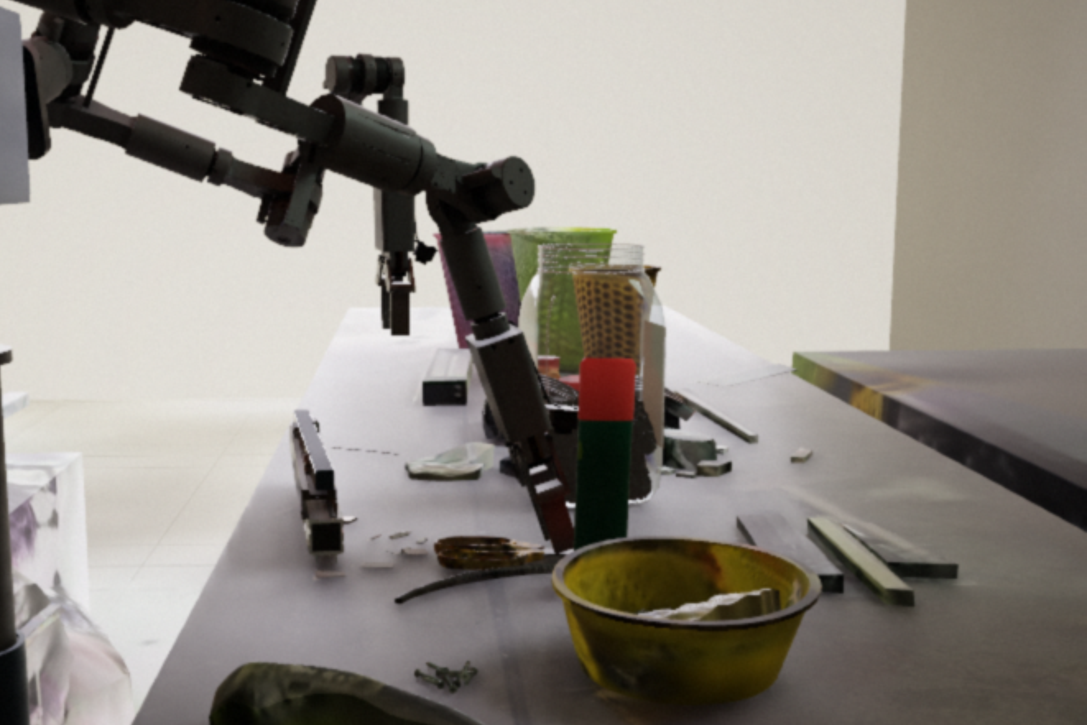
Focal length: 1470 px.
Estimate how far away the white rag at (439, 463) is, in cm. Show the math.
Real size ≈ 11.0 cm
Edge pixels: (404, 466), (493, 459)
Size in the image = √((493 - 404)² + (466 - 459)²) = 89 px
Distance = focal length × real size / size in the image = 1470 × 11.0 / 89 = 181.7 cm
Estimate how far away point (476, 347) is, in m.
1.319
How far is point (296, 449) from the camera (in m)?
1.576
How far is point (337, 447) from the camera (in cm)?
196.9
